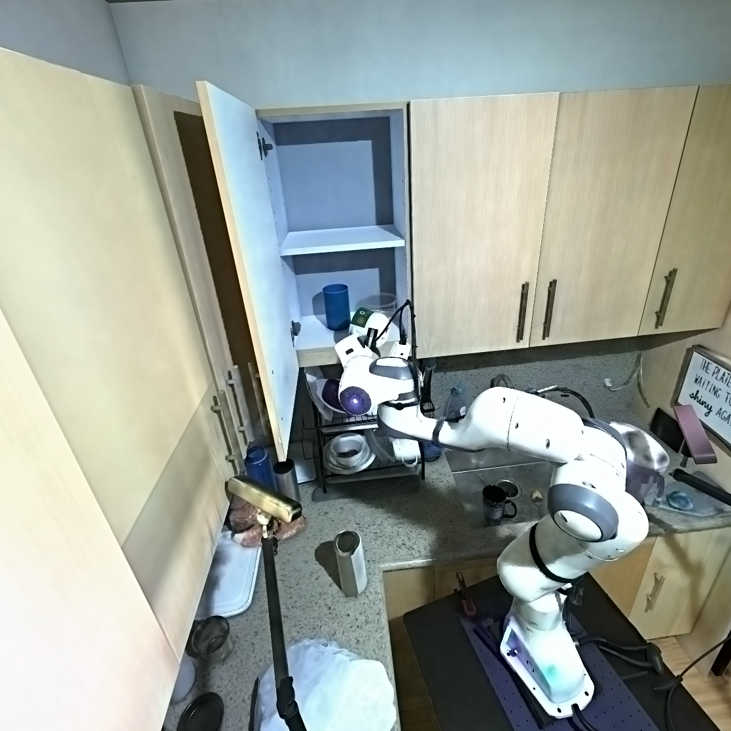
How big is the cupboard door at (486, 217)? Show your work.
Real size ≈ 77.1 cm
Edges: (484, 96), (489, 351)
Apparent size = √((489 − 484)² + (351 − 96)²) = 255 px
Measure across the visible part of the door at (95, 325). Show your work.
Real size ≈ 76.7 cm
Edges: (11, 51), (190, 630)
Apparent size = √((190 − 11)² + (630 − 51)²) = 606 px
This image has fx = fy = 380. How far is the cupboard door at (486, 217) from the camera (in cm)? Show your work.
Depth = focal length × real size ÷ apparent size = 380 × 77.1 ÷ 255 = 114.9 cm
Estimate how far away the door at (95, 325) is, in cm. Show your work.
Depth = focal length × real size ÷ apparent size = 380 × 76.7 ÷ 606 = 48.1 cm
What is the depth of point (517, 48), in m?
1.251
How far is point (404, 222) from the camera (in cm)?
116.6
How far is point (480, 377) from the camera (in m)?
1.711
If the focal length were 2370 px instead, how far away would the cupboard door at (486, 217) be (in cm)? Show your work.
Depth = focal length × real size ÷ apparent size = 2370 × 77.1 ÷ 255 = 716.6 cm
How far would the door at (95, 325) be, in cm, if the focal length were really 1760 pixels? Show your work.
Depth = focal length × real size ÷ apparent size = 1760 × 76.7 ÷ 606 = 222.8 cm
